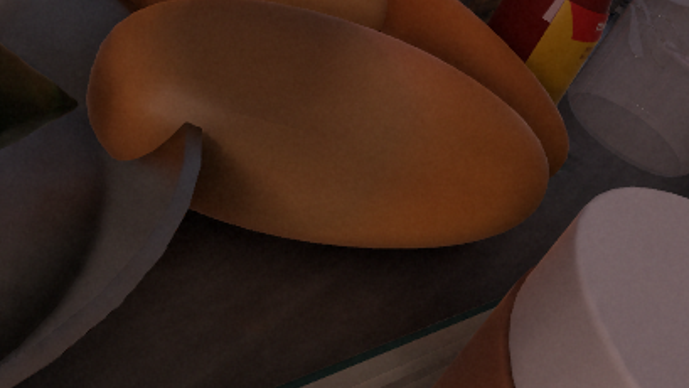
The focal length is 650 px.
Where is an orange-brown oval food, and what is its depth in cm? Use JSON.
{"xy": [277, 81], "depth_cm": 17.7}
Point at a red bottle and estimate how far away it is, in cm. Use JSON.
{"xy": [563, 29], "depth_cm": 31.0}
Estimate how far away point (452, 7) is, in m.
0.284
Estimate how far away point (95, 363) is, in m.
0.163
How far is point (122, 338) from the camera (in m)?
0.171
